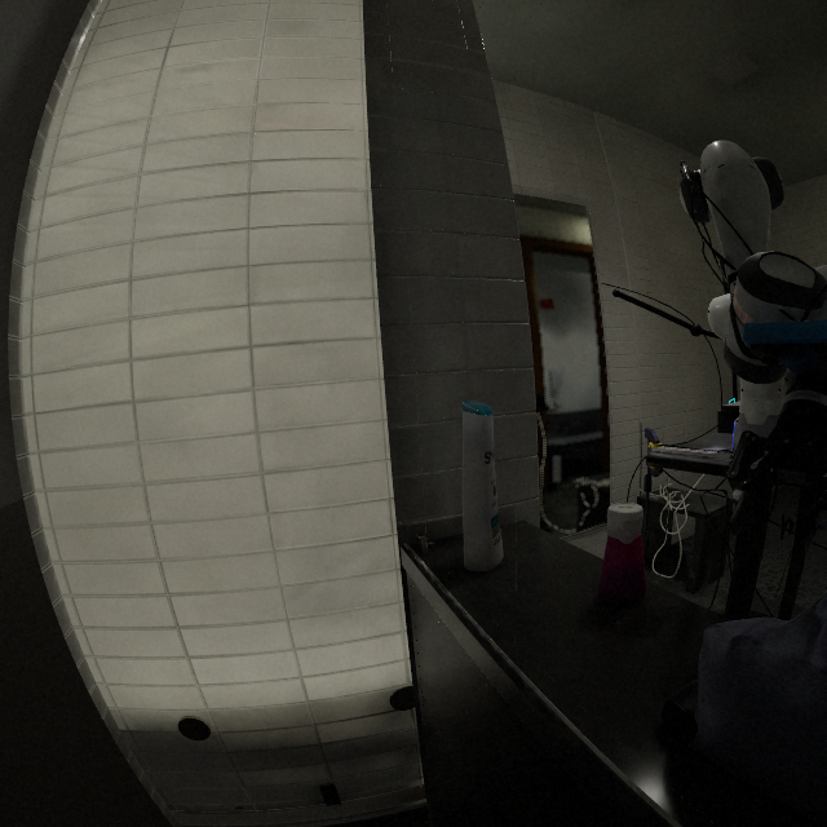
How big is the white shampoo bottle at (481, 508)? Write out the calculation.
Real span ≈ 21.4 cm
Endpoints: (477, 402), (484, 570)
Span in pixels = √((484 − 477)² + (570 − 402)²) = 168 px
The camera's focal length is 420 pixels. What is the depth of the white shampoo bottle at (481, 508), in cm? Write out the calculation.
Depth = focal length × real span ÷ span in pixels = 420 × 21.4 ÷ 168 = 53.5 cm
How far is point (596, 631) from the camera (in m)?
0.337
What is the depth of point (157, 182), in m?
0.617
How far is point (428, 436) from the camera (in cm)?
62.9
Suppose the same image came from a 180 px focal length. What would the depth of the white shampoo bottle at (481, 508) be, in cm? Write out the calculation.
Depth = focal length × real span ÷ span in pixels = 180 × 21.4 ÷ 168 = 22.9 cm
